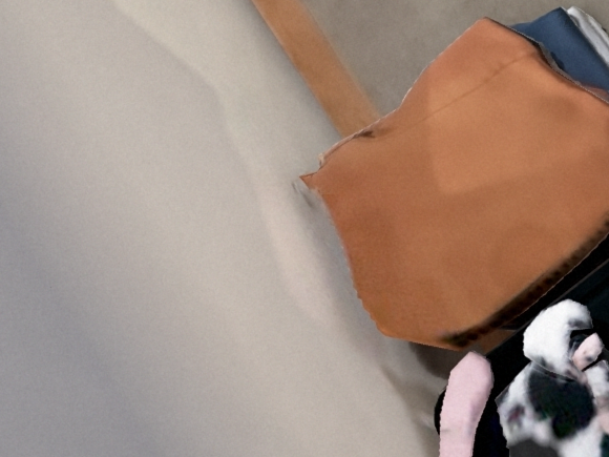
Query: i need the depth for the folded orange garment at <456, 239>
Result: 1.83 meters
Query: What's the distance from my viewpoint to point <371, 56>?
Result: 2.01 meters
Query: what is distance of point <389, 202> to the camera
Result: 1.86 meters
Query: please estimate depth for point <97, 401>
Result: 1.62 meters
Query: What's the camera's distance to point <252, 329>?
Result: 1.79 meters
